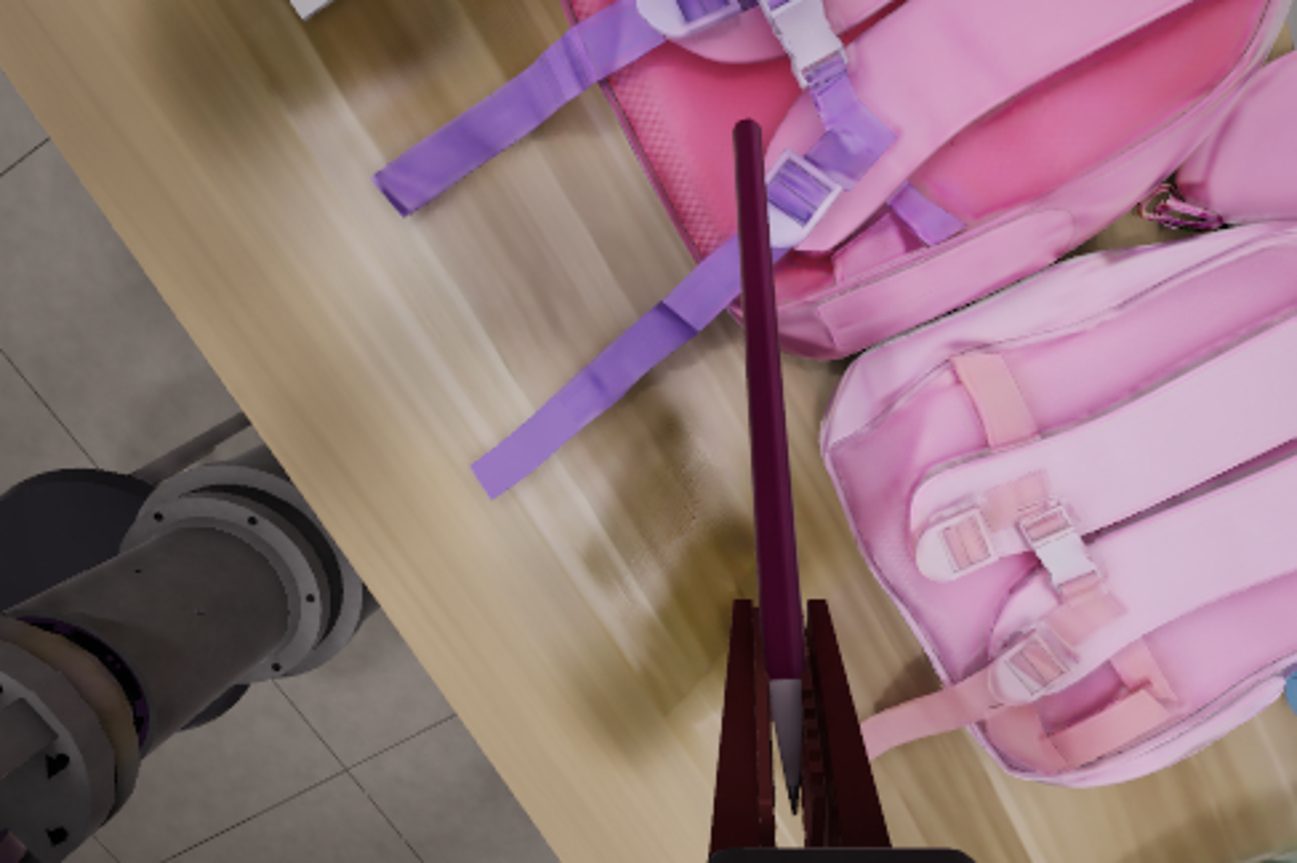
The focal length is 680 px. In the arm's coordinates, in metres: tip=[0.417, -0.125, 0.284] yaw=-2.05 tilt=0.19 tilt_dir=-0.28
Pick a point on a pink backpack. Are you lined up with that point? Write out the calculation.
Pink backpack: pixel (1087, 454)
Spot straight below the gripper: (770, 386)
Offset right in the picture ≈ 0.163 m
Offset up in the picture ≈ -0.025 m
Picture right, in the arm's axes = (cos(yaw), sin(yaw)) = (cos(-2.05), sin(-2.05)) = (-0.461, -0.887)
Picture up, in the arm's axes = (-sin(yaw), cos(yaw)) = (0.887, -0.461)
Move = offset right * picture right + offset up * picture up = 0.163 * (-0.461, -0.887) + (-0.025) * (0.887, -0.461) = (-0.097, -0.133) m
Target = tip + move = (0.417, -0.125) + (-0.097, -0.133) = (0.320, -0.258) m
Length of the move = sqrt((-0.097)^2 + (-0.133)^2) = 0.165 m
Lined up (within 0.02 m)? 0.165 >= 0.02, so no
